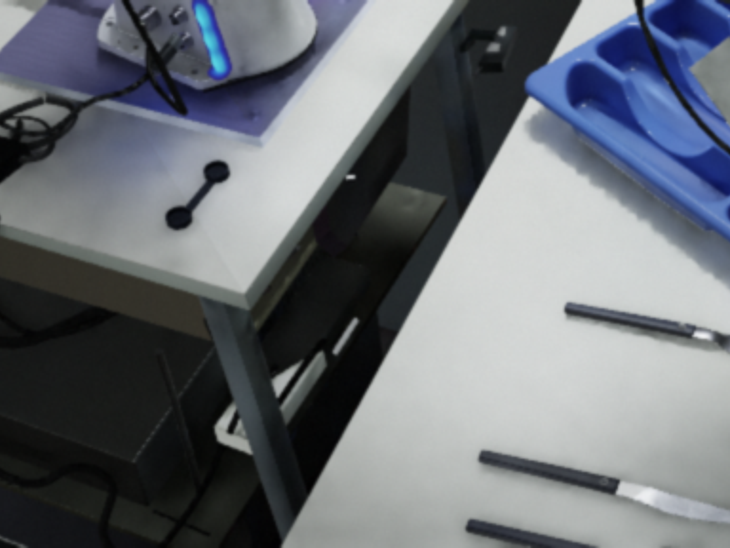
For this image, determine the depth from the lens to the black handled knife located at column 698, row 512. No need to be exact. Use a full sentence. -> The camera is separated from the black handled knife located at column 698, row 512 by 1.2m.
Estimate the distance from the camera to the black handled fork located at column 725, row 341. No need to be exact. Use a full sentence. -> The distance between the camera and the black handled fork located at column 725, row 341 comes out to 1.3m.
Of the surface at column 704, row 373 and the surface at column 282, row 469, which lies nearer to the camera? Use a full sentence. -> Out of the surface at column 704, row 373 and the surface at column 282, row 469, closest to the camera is the surface at column 704, row 373.
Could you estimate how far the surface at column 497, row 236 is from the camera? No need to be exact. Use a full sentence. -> The estimated depth of the surface at column 497, row 236 from the camera is 1.5m.
